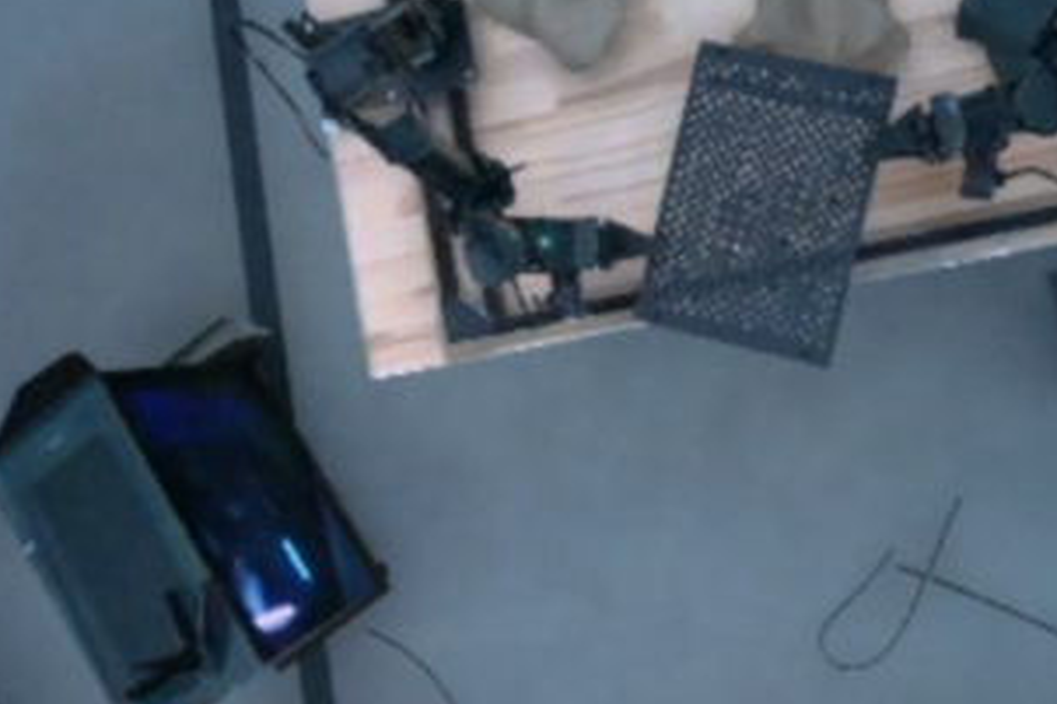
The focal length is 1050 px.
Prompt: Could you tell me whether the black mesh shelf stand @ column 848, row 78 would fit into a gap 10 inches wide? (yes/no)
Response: Yes.

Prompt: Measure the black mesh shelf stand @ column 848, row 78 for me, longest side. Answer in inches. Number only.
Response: 12.5

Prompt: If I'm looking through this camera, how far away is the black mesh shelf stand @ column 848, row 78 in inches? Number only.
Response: 44.8

